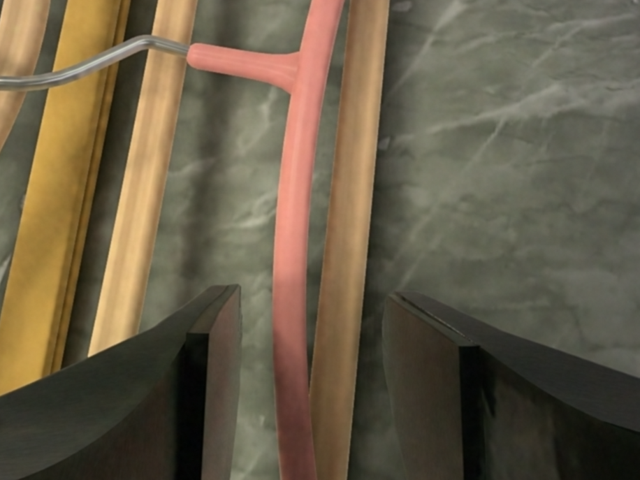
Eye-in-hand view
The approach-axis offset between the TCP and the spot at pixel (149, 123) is 3.8cm.
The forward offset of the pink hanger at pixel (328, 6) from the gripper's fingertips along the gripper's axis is 4.2cm.
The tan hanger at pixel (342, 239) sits 1.4cm from the gripper's fingertips.
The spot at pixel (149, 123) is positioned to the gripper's left.
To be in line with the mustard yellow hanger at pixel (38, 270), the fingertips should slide 6.2cm to the left.
